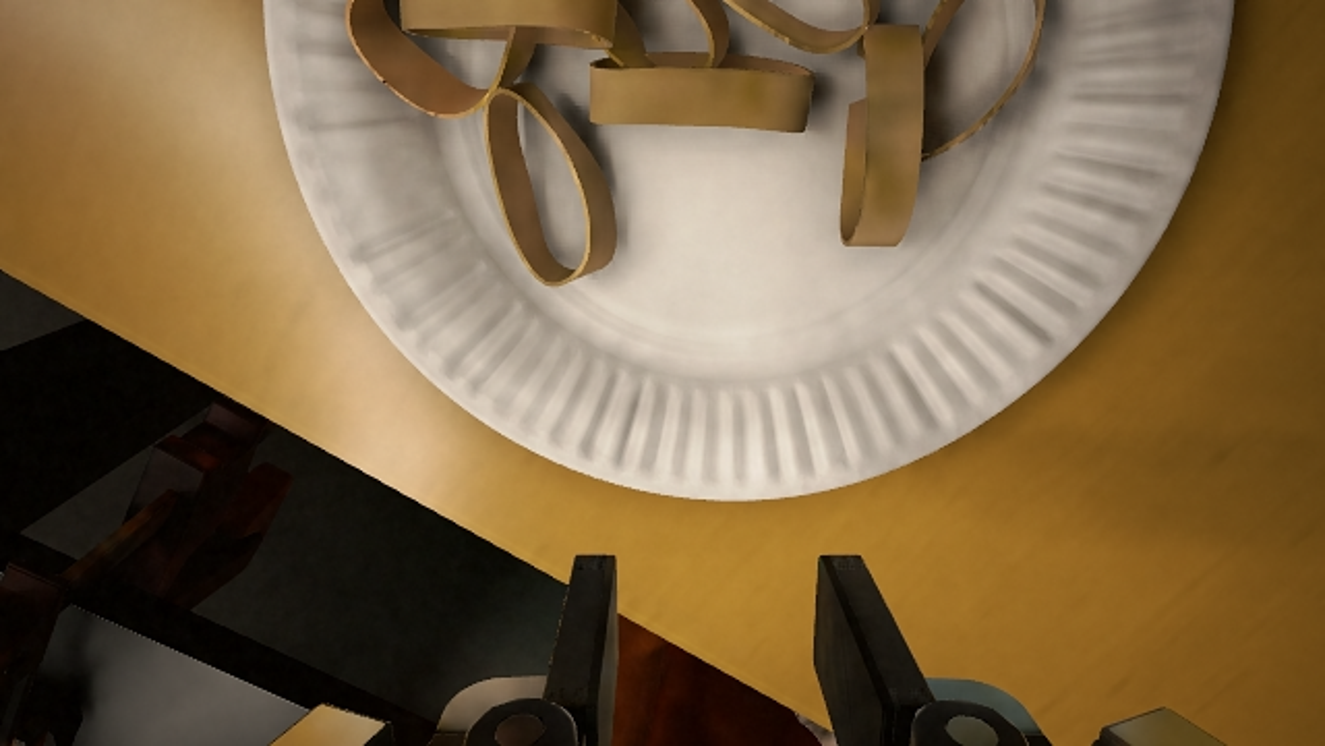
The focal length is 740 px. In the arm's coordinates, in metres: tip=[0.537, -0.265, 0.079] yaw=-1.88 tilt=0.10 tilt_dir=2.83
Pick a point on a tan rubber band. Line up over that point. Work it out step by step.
Tan rubber band: at (868, 168)
Going straight down, the gripper lands at: (692, 392)
Gap right in the image: about 0.041 m
Gap up in the image: about 0.066 m
Image right, in the arm's axes = (cos(yaw), sin(yaw)) = (cos(-1.88), sin(-1.88)) = (-0.304, -0.953)
Image up, in the arm's axes = (-sin(yaw), cos(yaw)) = (0.953, -0.304)
Move = gap right * image right + gap up * image up = 0.041 * (-0.304, -0.953) + 0.066 * (0.953, -0.304) = (0.050, -0.059) m
New position = tip + move = (0.537, -0.265) + (0.050, -0.059) = (0.587, -0.324) m
Length of the move = sqrt(0.050^2 + (-0.059)^2) = 0.077 m
Lined up already (within 0.02 m)? 0.077 >= 0.02, so no
